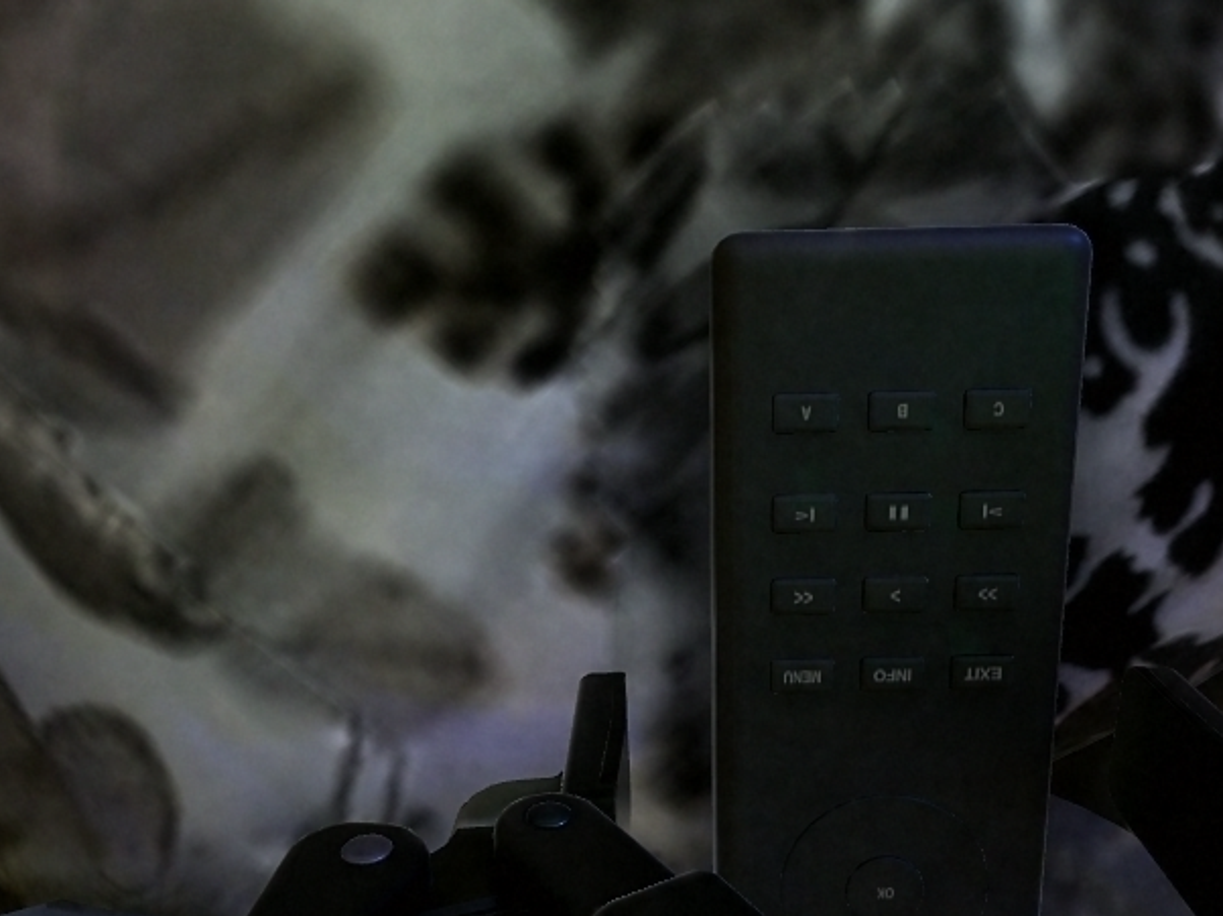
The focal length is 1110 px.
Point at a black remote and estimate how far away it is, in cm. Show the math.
Location: (838, 443)
Opposite edges: (711, 602), (1064, 602)
Apparent size = 1064 − 711 = 353 px
True size ≈ 5.0 cm
Depth = focal length × true size ÷ apparent size = 1110 × 5.0 ÷ 353 = 15.7 cm
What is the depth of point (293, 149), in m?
0.147
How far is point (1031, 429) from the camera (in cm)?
15.1
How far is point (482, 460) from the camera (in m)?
0.168
